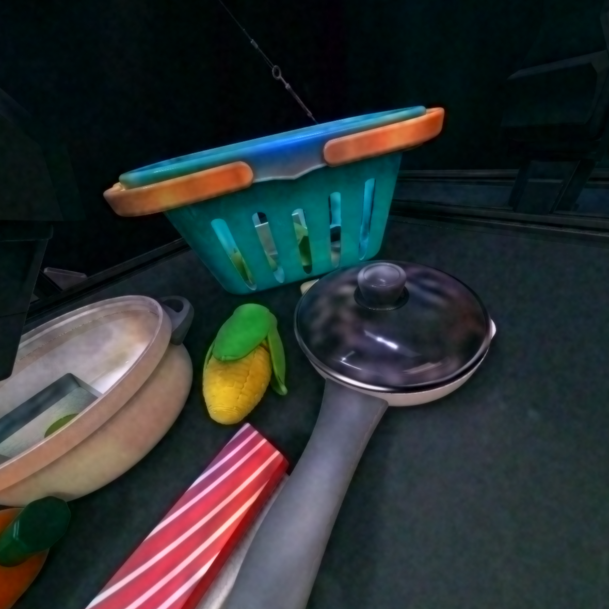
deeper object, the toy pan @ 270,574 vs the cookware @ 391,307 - The cookware.
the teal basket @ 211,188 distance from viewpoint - 6 in.
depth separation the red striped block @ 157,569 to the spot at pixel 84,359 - 4 in.
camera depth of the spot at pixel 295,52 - 16 in.
